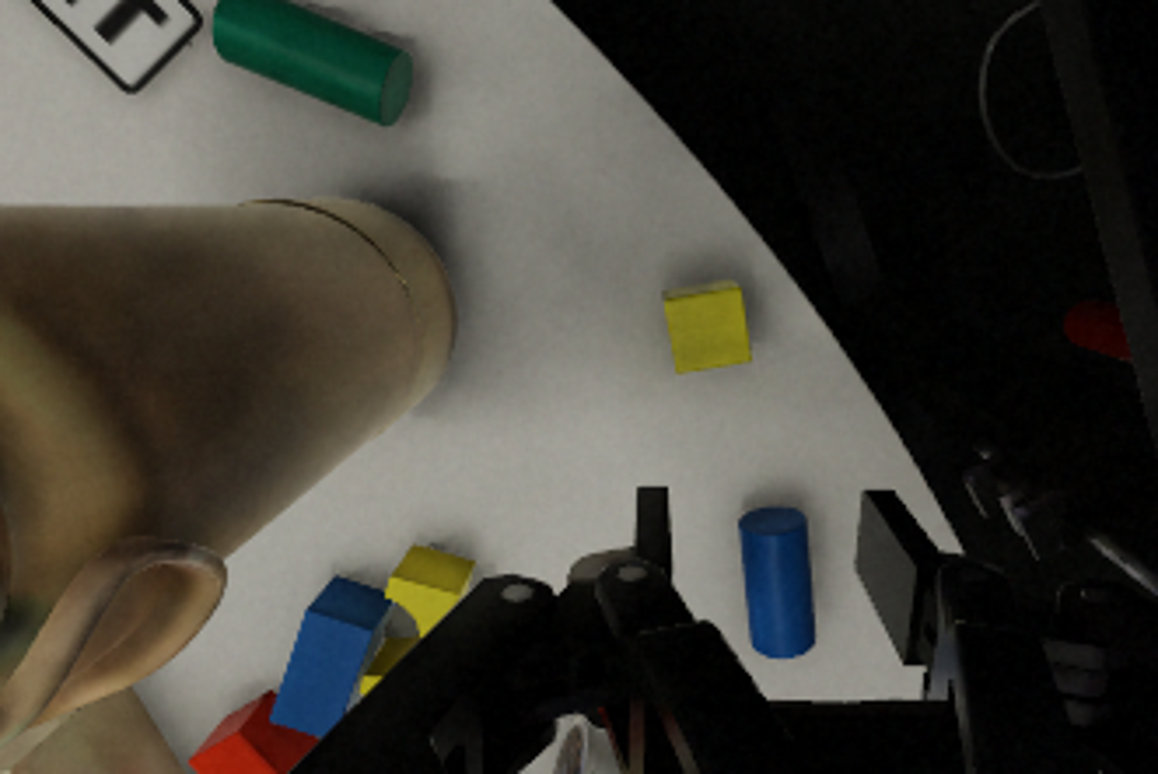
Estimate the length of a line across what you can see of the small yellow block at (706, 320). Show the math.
True size ≈ 3.2 cm
Opposite edges: (700, 284), (714, 367)
Size in the image = √((714 - 700)² + (367 - 284)²) = 84 px
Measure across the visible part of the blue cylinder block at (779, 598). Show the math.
True size ≈ 6.5 cm
Opposite edges: (770, 508), (785, 658)
Size in the image = √((785 - 770)² + (658 - 508)²) = 151 px
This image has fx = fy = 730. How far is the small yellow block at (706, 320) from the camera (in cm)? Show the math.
Distance from the camera = focal length · true size / size in the image = 730 · 3.2 / 84 = 27.8 cm
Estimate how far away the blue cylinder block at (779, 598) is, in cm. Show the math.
Distance from the camera = focal length · true size / size in the image = 730 · 6.5 / 151 = 31.4 cm
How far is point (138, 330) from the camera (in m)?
0.129
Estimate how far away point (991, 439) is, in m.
0.297
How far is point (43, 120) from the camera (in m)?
0.283
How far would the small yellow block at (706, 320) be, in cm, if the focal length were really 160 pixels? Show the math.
Distance from the camera = focal length · true size / size in the image = 160 · 3.2 / 84 = 6.1 cm
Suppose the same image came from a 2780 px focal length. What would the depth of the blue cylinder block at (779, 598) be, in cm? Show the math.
Distance from the camera = focal length · true size / size in the image = 2780 · 6.5 / 151 = 119.7 cm
